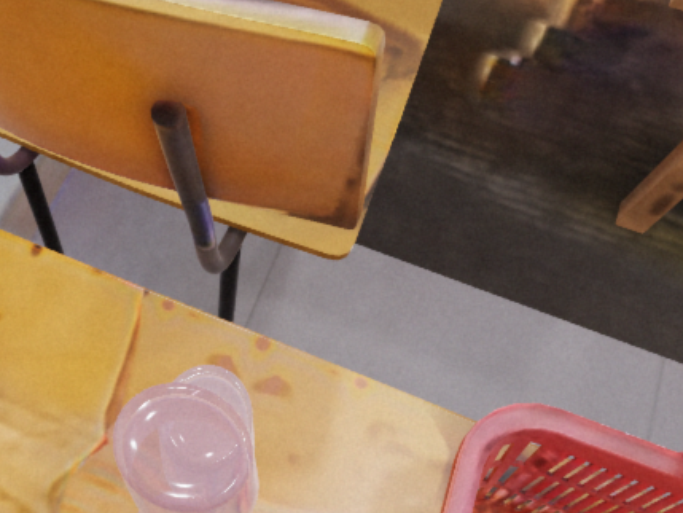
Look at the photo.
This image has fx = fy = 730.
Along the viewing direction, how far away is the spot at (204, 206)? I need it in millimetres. 488
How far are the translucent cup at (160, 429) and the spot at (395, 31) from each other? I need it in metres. 0.618
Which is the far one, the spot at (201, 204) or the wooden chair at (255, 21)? spot at (201, 204)
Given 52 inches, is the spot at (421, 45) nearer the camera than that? Yes.
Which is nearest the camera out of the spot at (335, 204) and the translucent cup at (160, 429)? translucent cup at (160, 429)
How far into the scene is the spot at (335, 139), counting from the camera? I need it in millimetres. 409
